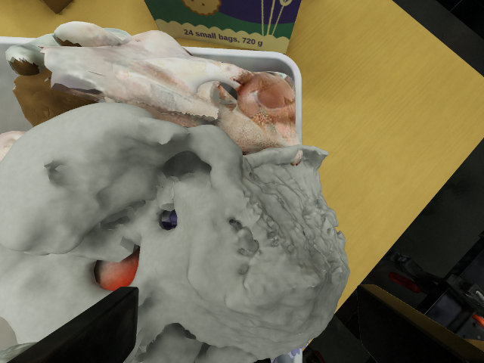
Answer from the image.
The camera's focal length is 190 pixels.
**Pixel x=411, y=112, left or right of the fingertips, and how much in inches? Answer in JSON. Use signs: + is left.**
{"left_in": -12.0}

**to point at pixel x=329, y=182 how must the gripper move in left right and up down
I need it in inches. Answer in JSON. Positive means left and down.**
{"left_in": -5.8, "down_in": -3.2}

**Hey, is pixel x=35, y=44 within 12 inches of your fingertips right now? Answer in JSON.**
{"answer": true}

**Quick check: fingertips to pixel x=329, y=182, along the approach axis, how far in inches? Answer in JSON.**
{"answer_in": 9.0}

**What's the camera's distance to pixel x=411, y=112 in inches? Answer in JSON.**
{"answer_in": 13.3}

